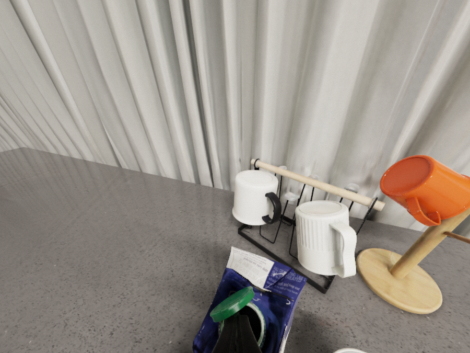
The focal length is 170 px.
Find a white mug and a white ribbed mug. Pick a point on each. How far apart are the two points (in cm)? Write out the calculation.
White mug: at (249, 204), depth ~ 32.1 cm
White ribbed mug: at (326, 255), depth ~ 24.6 cm
Gap in the image plane ~ 13.1 cm
Depth gap = 32.1 - 24.6 = 7.5 cm
Total distance = sqrt(gap in the image plane**2 + depth gap**2) = sqrt(13.1**2 + 7.5**2) = 15.1 cm
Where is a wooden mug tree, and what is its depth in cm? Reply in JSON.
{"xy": [385, 279], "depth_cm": 31.7}
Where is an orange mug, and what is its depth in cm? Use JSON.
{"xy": [429, 193], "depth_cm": 20.5}
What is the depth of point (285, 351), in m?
0.241
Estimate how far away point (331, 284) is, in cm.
32.2
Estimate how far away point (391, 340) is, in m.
0.252
